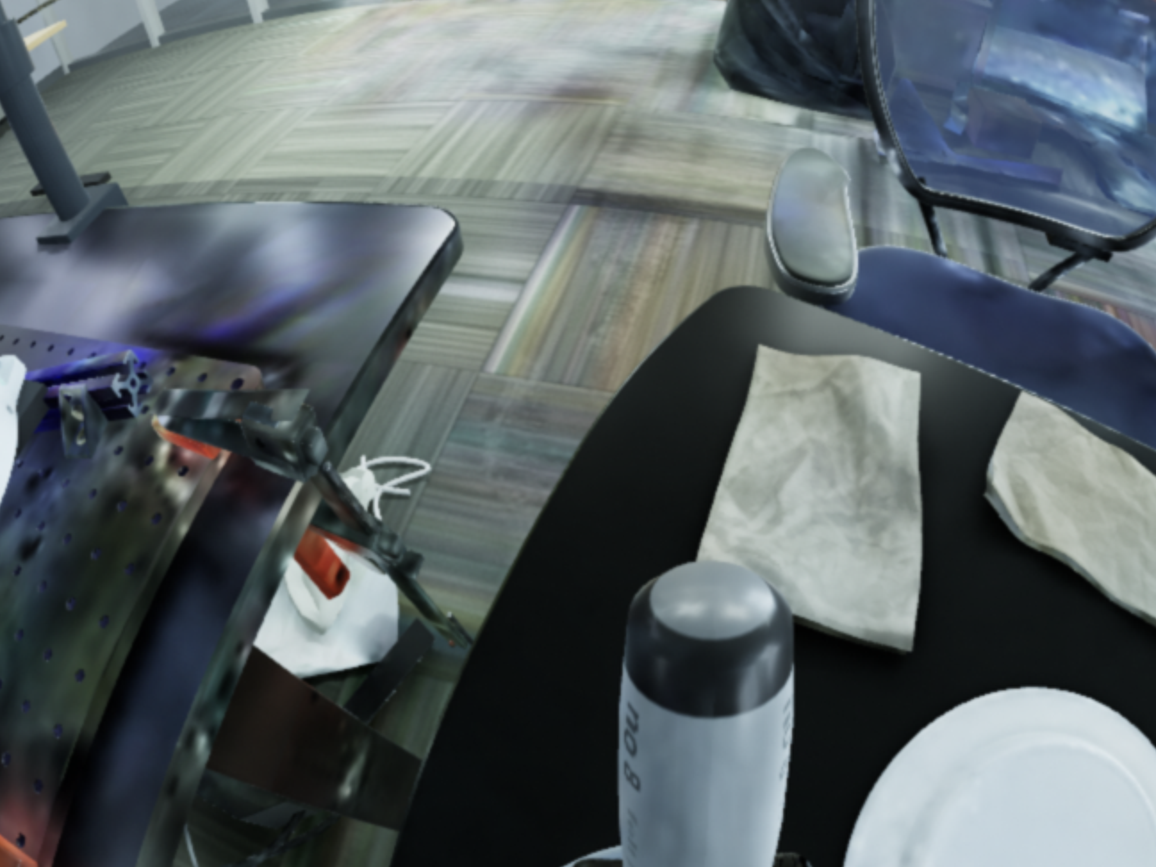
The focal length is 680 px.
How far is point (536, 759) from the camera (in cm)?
27.2
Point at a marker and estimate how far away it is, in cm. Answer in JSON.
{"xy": [707, 857], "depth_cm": 3.6}
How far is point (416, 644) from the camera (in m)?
0.98
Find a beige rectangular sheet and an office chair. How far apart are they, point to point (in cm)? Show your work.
Beige rectangular sheet: at (814, 450), depth ≈ 35.8 cm
Office chair: at (1021, 81), depth ≈ 74.1 cm
Difference across the image ≈ 66.2 cm
Depth difference = 74.1 - 35.8 = 38.3 cm
Straight-line distance = √(difference across the image² + depth difference²) = √(66.2² + 38.3²) = 76.5 cm
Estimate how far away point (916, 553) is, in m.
0.32
